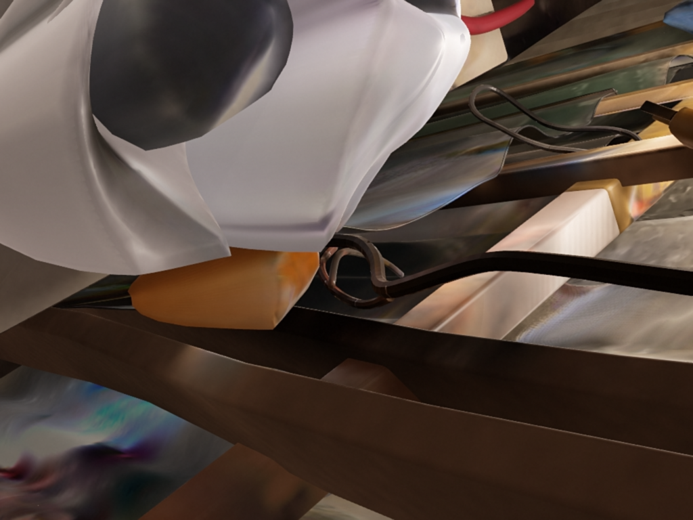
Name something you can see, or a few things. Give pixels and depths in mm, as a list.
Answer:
- electrical plug (675, 124): 340 mm
- dark cable (494, 261): 256 mm
- red handled pliers (505, 15): 612 mm

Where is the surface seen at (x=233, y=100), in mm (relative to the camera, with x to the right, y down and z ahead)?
(-37, -52, 257)

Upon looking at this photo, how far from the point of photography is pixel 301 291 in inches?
12.11

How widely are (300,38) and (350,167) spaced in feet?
0.169

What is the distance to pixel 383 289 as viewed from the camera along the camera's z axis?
306 mm

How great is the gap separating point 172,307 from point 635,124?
0.475 m

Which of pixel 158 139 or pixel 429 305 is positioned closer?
pixel 158 139

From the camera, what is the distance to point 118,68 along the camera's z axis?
24.7 cm

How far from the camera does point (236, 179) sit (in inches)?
11.09

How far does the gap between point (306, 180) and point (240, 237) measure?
0.048 meters

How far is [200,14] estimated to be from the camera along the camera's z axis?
24.7cm

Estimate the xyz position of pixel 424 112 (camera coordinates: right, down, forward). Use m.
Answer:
(0.029, -0.054, 0.292)

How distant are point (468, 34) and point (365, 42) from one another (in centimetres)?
6.3

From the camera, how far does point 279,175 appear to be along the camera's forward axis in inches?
10.56

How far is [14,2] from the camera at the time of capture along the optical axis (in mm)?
322

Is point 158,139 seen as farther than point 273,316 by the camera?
No

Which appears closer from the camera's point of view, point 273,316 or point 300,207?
point 300,207

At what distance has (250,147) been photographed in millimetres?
278
